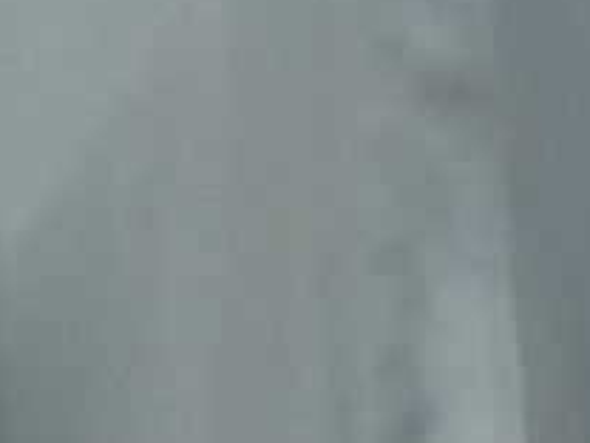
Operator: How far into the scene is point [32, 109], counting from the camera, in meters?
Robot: 0.167m
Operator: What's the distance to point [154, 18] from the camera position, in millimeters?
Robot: 158mm
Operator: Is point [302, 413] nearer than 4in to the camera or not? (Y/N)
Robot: N
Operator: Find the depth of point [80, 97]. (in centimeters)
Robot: 16.0cm
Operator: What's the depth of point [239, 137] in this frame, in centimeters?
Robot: 14.6cm
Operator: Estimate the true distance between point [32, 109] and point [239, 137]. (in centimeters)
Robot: 2.9cm
